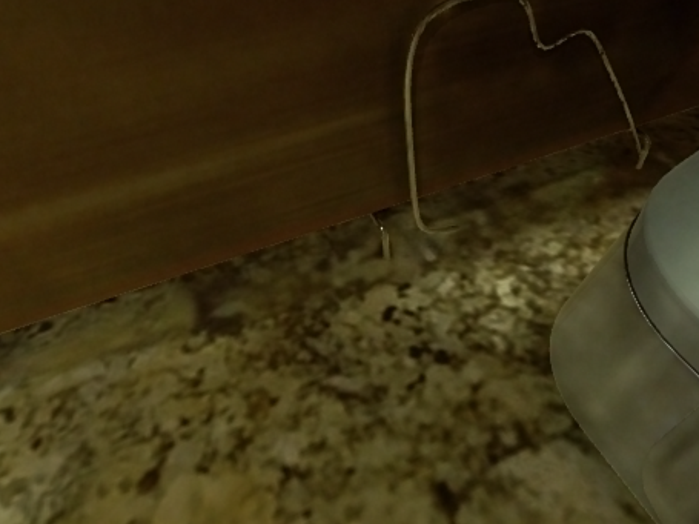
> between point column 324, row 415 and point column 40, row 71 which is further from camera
Point column 324, row 415
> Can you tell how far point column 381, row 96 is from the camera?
~179 mm
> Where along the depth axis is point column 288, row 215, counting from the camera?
~199 mm
